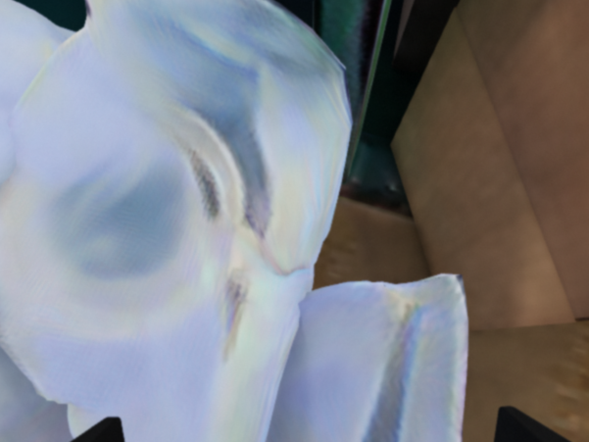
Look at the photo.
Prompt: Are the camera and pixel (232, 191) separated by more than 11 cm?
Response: Yes.

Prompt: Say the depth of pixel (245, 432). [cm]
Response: About 18.0 cm.

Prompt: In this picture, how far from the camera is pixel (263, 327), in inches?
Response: About 7.6 in.

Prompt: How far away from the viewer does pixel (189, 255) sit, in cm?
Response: About 23.1 cm.

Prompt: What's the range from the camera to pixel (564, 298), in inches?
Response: About 8.7 in.

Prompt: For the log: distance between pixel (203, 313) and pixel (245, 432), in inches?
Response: About 2.1 in.

